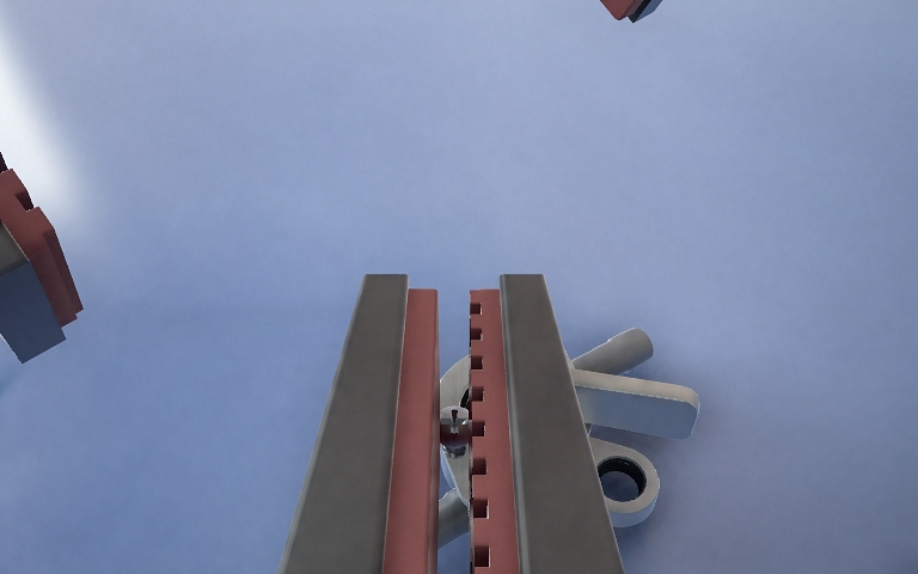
Operator: Please report the distance between the fingertips and the grey metal tap lever. Report lengths in centimetres. Round it.
Robot: 2 centimeters
